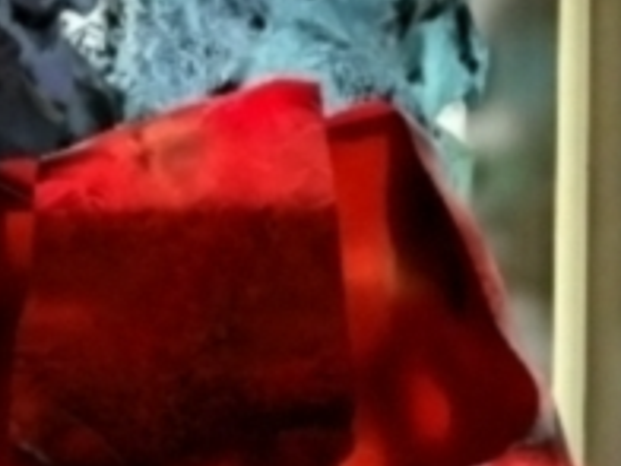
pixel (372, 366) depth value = 11 inches.
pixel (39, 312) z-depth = 6 inches.
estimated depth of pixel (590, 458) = 13 inches.
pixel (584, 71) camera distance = 15 inches.
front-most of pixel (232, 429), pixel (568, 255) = Pixel (232, 429).
